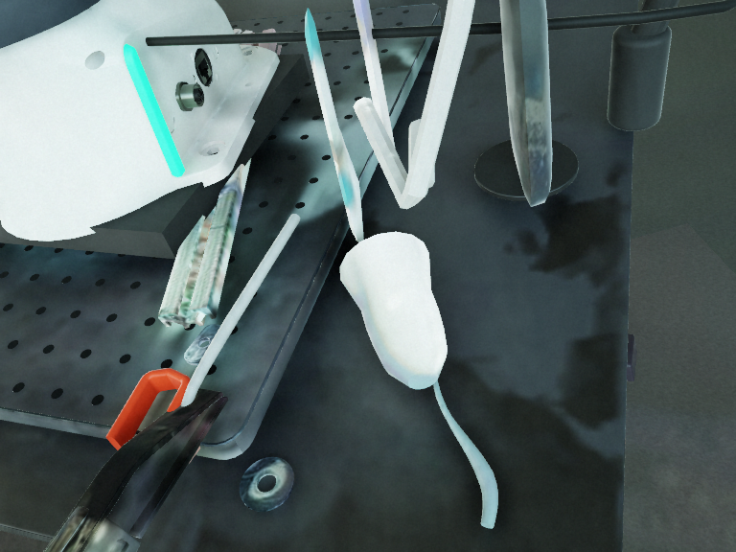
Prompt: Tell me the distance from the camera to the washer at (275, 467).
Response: Roughly 28.5 cm from the viewpoint.

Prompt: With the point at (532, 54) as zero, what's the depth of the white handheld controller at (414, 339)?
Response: About 4.6 cm further away.

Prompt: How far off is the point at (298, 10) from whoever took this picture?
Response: 67.1 cm from the camera.

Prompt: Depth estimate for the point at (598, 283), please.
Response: It's about 32.5 cm away.

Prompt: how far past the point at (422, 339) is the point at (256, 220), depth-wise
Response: Close to 10.4 cm.

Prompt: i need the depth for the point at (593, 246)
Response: Approximately 34.4 cm.

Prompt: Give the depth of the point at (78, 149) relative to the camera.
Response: That's 33.9 cm.

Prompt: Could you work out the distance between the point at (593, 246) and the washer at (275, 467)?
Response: My estimate is 20.1 cm.

